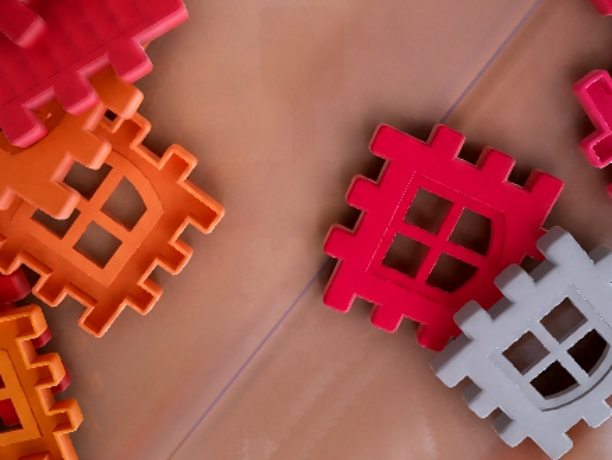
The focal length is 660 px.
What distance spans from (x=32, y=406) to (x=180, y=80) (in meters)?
0.10

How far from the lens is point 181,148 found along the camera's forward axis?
0.547ft

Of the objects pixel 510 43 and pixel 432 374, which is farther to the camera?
pixel 432 374

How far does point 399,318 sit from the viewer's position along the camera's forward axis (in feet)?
0.57

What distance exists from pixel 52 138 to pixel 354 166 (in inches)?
2.85

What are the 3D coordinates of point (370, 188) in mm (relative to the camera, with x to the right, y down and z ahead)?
(16, -10, 166)

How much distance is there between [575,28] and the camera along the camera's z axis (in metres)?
0.16

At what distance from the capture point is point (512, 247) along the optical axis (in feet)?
0.56

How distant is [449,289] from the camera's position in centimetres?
17.9

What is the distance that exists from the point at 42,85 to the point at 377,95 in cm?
7.7

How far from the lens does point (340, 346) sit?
0.599ft

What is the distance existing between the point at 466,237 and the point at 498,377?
3.8 cm

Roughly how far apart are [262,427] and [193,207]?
0.220ft

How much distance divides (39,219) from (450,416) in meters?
0.12

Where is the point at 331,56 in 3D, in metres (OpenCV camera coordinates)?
(0.006, -0.042, 0.164)

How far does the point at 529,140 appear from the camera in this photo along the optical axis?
0.17m

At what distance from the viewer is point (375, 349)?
0.18 m

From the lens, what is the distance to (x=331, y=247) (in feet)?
0.56

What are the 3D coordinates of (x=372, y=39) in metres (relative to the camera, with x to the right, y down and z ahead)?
(0.016, -0.046, 0.164)
